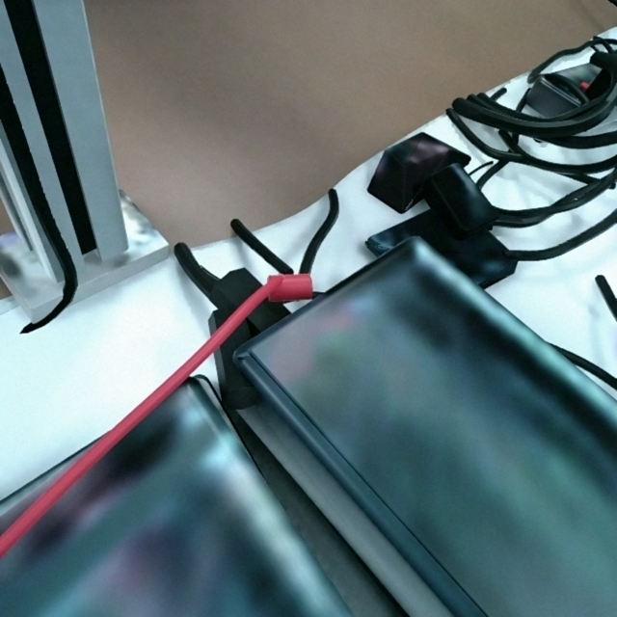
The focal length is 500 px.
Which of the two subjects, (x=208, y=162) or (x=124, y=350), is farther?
(x=208, y=162)

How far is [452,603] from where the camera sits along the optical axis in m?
0.16

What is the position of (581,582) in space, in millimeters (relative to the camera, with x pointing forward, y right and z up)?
(170, 93, -94)

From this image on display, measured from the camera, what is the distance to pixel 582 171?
1.009 feet

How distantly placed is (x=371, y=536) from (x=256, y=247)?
0.16m

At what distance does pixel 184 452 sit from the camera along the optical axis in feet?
0.57

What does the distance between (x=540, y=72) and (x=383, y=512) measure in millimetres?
456

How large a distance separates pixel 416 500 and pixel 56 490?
118 mm

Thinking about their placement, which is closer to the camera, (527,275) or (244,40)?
(527,275)

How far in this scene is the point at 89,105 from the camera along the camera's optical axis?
187 mm

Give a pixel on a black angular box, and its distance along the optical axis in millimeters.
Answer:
[418,151], 350 millimeters

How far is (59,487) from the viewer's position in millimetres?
147

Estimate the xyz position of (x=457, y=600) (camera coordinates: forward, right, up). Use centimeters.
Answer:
(16.1, 4.8, -9.5)

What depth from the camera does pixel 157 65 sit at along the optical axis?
368 millimetres

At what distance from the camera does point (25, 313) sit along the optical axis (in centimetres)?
24.4

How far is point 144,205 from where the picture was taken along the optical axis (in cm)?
29.2

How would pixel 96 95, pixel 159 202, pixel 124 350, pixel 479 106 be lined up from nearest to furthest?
1. pixel 96 95
2. pixel 124 350
3. pixel 159 202
4. pixel 479 106
